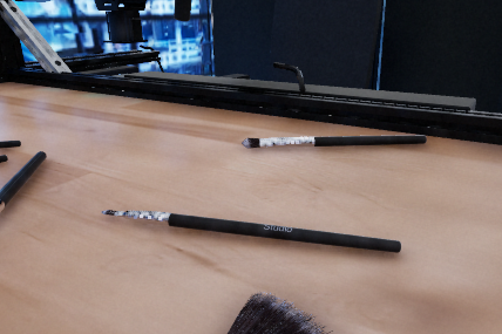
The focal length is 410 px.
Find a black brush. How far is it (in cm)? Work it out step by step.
Position in the image: (399, 138)
Edge pixels: (241, 143), (426, 139)
Apparent size = √((426 - 241)² + (143 - 139)²) = 185 px
Physical size ≈ 13.7 cm
Depth = focal length × physical size / apparent size = 410 × 13.7 / 185 = 30.4 cm
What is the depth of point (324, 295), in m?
0.147
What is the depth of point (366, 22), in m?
1.420
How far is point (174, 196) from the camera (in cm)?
22.9
